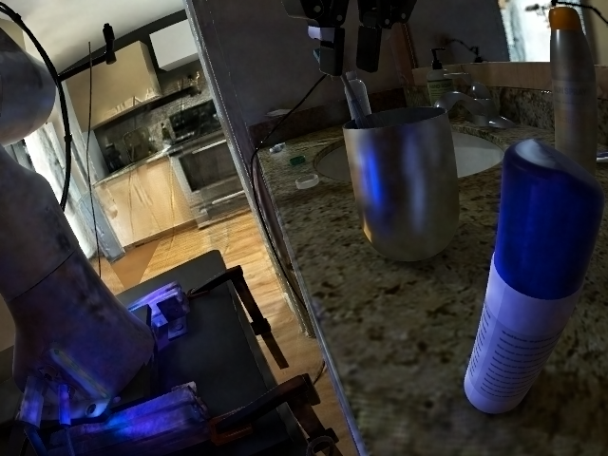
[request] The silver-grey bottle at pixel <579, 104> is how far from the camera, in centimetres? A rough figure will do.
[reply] 18
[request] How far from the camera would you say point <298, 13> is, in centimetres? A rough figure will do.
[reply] 15
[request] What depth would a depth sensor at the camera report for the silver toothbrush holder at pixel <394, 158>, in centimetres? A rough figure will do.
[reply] 17
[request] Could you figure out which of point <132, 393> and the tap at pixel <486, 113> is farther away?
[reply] tap at pixel <486, 113>
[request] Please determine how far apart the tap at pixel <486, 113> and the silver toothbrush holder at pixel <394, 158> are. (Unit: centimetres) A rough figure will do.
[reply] 51
